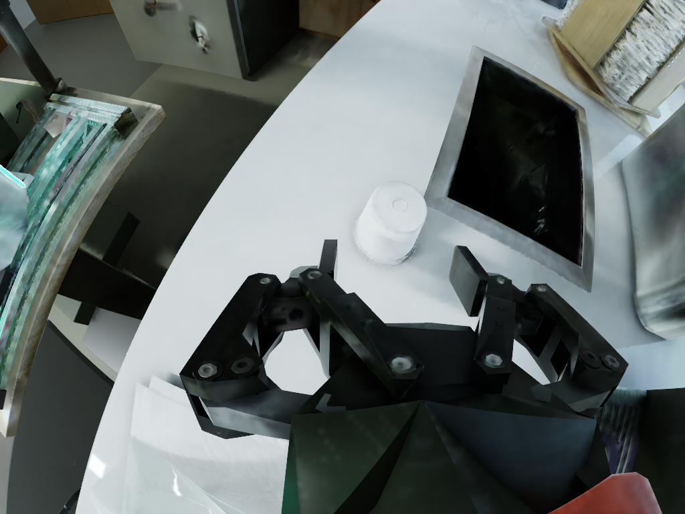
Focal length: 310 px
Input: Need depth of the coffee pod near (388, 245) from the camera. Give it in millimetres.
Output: 196 millimetres
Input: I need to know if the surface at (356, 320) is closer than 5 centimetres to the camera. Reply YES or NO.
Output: NO
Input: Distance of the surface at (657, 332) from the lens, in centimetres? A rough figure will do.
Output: 21 centimetres
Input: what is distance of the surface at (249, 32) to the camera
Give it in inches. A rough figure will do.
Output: 46 inches
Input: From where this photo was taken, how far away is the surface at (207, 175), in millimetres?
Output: 1218 millimetres
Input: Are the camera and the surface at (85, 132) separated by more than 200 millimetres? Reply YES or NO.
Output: YES
